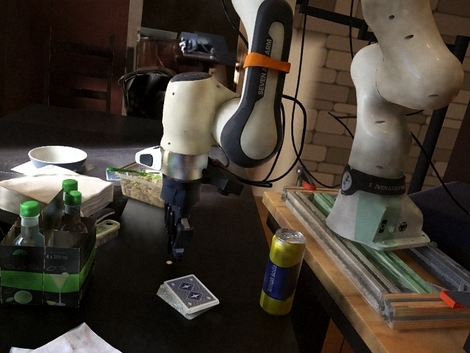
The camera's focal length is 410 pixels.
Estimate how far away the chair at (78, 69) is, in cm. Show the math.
True size ≈ 39.1 cm
Edges: (44, 67), (112, 71)
Size in pixels = √((112 − 44)² + (71 − 67)²) = 68 px
Depth = focal length × true size / size in pixels = 410 × 39.1 / 68 = 235.8 cm
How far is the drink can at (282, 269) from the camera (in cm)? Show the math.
True size ≈ 15.1 cm
Edges: (272, 314), (292, 229)
Size in pixels = √((292 − 272)² + (314 − 229)²) = 87 px
Depth = focal length × true size / size in pixels = 410 × 15.1 / 87 = 71.2 cm
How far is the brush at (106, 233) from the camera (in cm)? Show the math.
True size ≈ 4.4 cm
Edges: (101, 221), (110, 240)
Size in pixels = √((110 − 101)² + (240 − 221)²) = 21 px
Depth = focal length × true size / size in pixels = 410 × 4.4 / 21 = 85.9 cm
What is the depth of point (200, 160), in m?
0.72
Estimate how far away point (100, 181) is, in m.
0.95
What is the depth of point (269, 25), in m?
0.61
